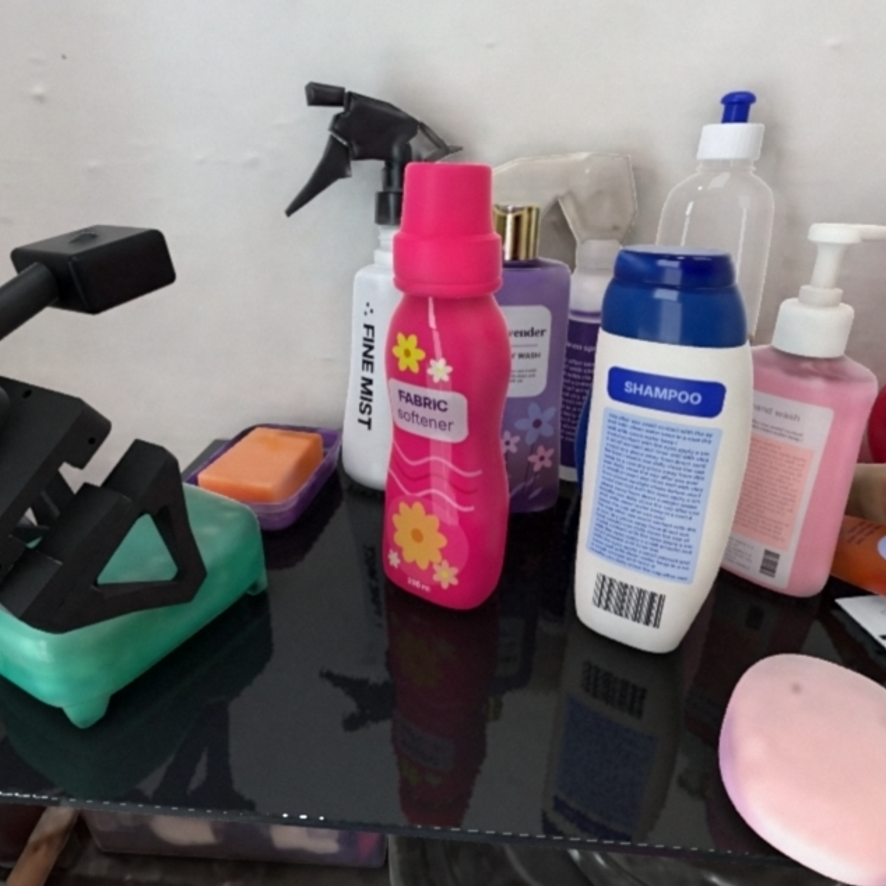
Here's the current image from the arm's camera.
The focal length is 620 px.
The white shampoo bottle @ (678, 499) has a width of 63 mm.
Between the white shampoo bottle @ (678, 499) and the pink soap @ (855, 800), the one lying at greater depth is the white shampoo bottle.
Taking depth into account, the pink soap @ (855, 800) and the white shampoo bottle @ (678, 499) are 109 mm apart.
